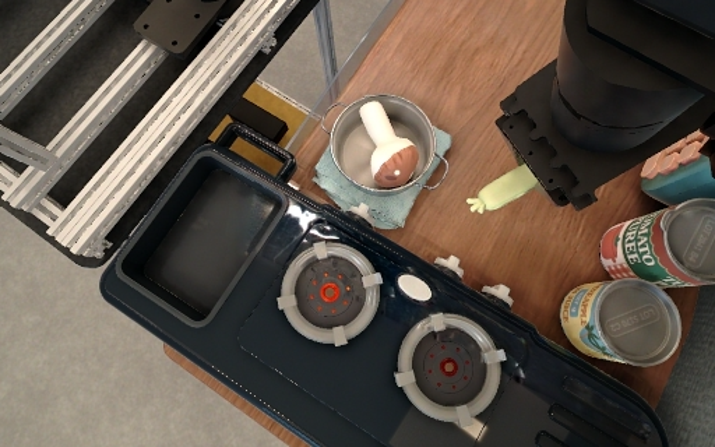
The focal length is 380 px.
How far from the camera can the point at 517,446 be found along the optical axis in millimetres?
291

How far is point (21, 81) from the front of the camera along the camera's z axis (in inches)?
16.83

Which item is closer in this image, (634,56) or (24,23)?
(634,56)

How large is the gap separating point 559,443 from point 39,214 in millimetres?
532

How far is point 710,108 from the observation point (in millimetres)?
190

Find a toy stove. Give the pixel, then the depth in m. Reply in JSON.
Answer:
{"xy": [226, 284], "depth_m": 0.354}

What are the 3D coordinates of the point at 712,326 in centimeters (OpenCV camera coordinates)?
(31.2, 9.0, 33.7)

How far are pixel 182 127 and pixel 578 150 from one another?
14.53 inches

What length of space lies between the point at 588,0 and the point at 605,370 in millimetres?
335

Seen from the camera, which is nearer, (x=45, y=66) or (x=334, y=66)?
(x=45, y=66)

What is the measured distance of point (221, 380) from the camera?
0.310 m

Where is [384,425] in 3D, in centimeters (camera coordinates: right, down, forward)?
(2.1, 15.4, 29.4)

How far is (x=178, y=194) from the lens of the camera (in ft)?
1.147

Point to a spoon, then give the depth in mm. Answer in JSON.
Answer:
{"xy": [525, 183], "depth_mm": 303}

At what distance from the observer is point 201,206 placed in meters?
0.371

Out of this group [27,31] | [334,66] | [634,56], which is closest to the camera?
[634,56]

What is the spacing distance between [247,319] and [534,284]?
0.262 meters

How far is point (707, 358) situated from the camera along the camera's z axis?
32.4cm

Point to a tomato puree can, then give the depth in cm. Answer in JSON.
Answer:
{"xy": [633, 253], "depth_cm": 31.9}

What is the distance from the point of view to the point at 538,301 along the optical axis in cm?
35.8
